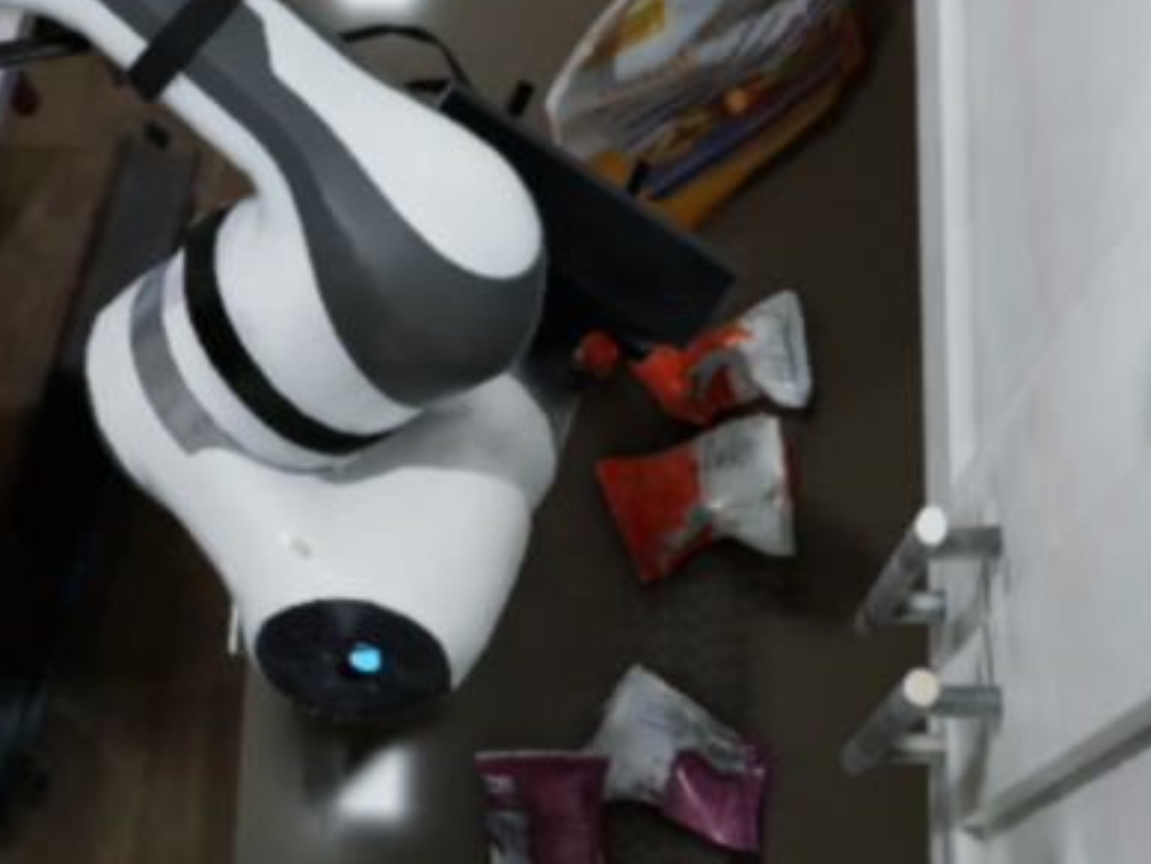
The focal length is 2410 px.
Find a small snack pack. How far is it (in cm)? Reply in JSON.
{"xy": [778, 334], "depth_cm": 134.2}
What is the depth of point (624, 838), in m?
1.295
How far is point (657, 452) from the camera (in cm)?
136.4
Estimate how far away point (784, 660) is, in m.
1.324
